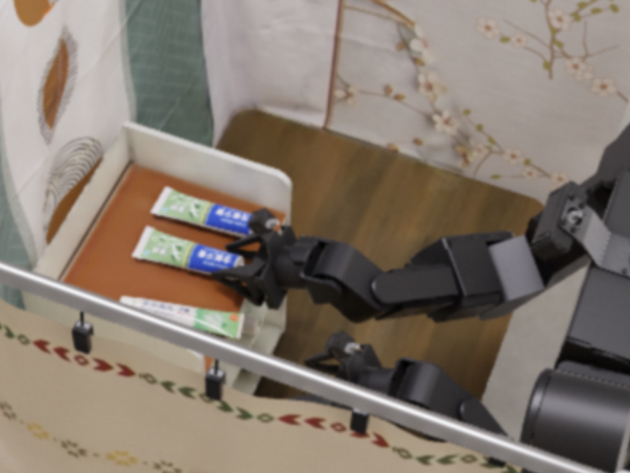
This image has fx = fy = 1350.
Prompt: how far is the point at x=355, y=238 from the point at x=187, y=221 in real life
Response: 1.6ft

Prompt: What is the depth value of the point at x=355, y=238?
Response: 7.7ft

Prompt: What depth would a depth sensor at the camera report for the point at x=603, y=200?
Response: 5.6ft

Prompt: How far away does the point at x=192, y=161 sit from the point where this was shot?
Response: 6.4ft

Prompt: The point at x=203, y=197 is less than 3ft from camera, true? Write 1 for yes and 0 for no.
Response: 0

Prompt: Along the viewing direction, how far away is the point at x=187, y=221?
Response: 6.3ft

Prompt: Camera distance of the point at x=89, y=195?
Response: 6.2ft

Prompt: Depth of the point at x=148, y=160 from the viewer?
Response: 6.5ft

